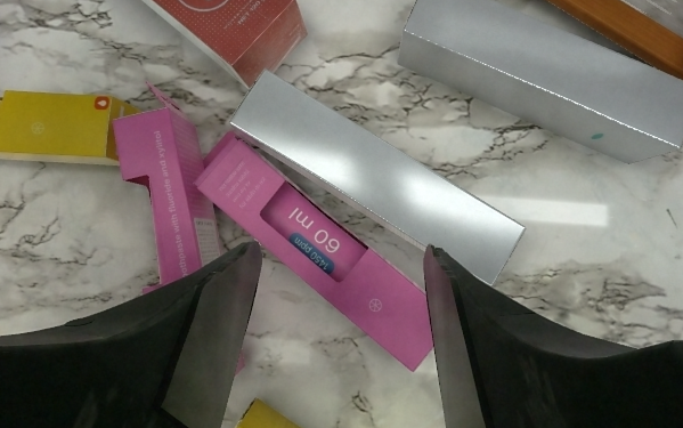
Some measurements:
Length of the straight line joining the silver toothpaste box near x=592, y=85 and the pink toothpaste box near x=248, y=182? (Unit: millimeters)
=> 201mm
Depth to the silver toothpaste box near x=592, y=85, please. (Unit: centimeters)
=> 20.4cm
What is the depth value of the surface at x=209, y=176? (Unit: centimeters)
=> 22.5cm
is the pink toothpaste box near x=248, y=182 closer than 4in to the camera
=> nope
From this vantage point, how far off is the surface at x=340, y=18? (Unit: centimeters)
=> 26.0cm
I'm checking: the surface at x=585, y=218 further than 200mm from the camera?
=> yep
